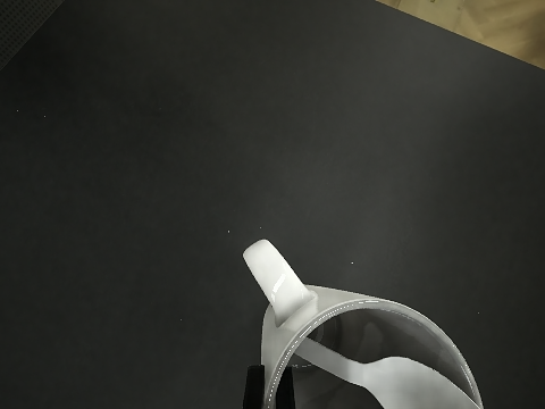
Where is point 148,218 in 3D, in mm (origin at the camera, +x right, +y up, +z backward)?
(-133, -15, -263)

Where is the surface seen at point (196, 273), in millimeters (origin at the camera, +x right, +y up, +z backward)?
(-78, -70, -253)

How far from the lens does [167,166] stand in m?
0.278

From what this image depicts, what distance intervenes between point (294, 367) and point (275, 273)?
0.421 ft

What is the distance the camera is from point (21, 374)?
0.737 feet

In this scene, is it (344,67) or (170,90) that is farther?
(344,67)

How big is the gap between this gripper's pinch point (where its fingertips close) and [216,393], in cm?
16.5

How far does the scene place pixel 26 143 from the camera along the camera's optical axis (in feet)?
0.904

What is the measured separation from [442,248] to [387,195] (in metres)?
0.080

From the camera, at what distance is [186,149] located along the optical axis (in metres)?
0.283

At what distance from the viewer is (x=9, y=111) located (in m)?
0.283

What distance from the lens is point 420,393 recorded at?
0.113 meters

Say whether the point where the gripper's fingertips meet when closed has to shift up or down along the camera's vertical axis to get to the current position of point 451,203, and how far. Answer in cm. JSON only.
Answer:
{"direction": "up", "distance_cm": 7.9}

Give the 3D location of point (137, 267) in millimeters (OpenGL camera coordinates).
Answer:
(-138, -64, -251)

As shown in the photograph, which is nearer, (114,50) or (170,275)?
(170,275)

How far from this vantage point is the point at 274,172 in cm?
28.2

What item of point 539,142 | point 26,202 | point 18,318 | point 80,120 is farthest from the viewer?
point 539,142

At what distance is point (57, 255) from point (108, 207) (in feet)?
0.217

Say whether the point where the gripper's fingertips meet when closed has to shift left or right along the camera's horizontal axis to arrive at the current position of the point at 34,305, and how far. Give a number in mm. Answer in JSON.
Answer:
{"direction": "left", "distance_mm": 230}

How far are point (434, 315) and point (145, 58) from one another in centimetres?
44.4

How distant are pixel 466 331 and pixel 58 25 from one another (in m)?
0.594

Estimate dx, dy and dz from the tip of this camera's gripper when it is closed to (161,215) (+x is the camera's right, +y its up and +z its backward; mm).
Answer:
(-118, 67, -159)

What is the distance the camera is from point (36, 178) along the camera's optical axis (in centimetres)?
26.7

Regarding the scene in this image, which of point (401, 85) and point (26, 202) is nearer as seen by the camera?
point (26, 202)

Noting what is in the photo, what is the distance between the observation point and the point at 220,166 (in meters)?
0.281

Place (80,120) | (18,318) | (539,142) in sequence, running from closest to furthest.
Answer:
1. (18,318)
2. (80,120)
3. (539,142)

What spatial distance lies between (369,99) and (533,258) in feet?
0.838
